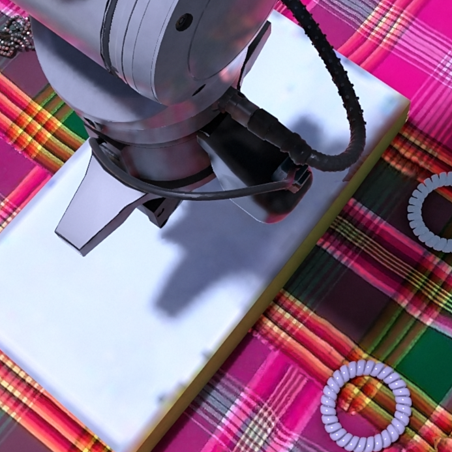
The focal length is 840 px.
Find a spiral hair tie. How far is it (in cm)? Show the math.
Pixel: (400, 424)
Edges: (321, 406), (409, 406)
Span in the image = 409 − 321 = 88 px
Real span ≈ 5.4 cm
Distance = focal length × real span ÷ span in the image = 840 × 5.4 ÷ 88 = 51.5 cm
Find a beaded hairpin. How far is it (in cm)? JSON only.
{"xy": [10, 38], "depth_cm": 60.1}
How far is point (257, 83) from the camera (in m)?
0.563
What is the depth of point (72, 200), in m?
0.393
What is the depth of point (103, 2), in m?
0.230
